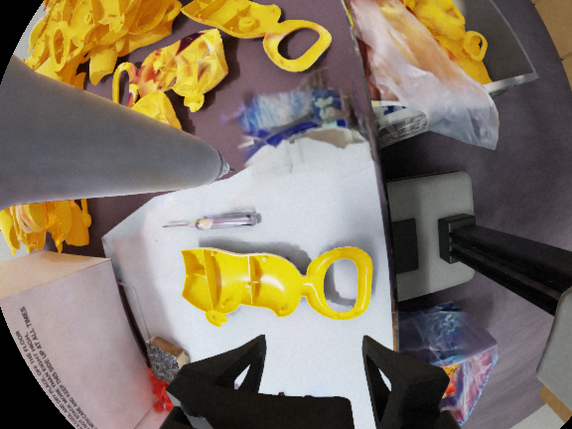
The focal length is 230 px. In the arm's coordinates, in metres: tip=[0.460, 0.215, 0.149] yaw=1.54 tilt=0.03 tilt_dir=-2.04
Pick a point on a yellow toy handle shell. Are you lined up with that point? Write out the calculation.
Yellow toy handle shell: pixel (228, 288)
Where the gripper would land: (318, 286)
Gap right in the image ~ -0.110 m
Gap up in the image ~ -0.017 m
Image right, in the arm's axes = (cos(yaw), sin(yaw)) = (cos(1.54), sin(1.54)) = (0.031, 1.000)
Image up, in the arm's axes = (-sin(yaw), cos(yaw)) = (-1.000, 0.031)
Move = gap right * image right + gap up * image up = -0.110 * (0.031, 1.000) + (-0.017) * (-1.000, 0.031) = (0.014, -0.111) m
Target = tip + move = (0.460, 0.215) + (0.014, -0.111) = (0.474, 0.104) m
Length of the move = sqrt(0.014**2 + (-0.111)**2) = 0.112 m
Lined up (within 0.02 m)? 0.112 >= 0.02, so no
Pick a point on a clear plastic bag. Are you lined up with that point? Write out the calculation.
Clear plastic bag: pixel (405, 54)
Where the gripper would land: (318, 286)
Gap right in the image ~ 0.126 m
Gap up in the image ~ 0.301 m
Image right, in the arm's axes = (cos(yaw), sin(yaw)) = (cos(1.54), sin(1.54)) = (0.031, 1.000)
Image up, in the arm's axes = (-sin(yaw), cos(yaw)) = (-1.000, 0.031)
Move = gap right * image right + gap up * image up = 0.126 * (0.031, 1.000) + 0.301 * (-1.000, 0.031) = (-0.297, 0.135) m
Target = tip + move = (0.460, 0.215) + (-0.297, 0.135) = (0.163, 0.350) m
Length of the move = sqrt((-0.297)**2 + 0.135**2) = 0.326 m
Lined up (within 0.02 m)? 0.326 >= 0.02, so no
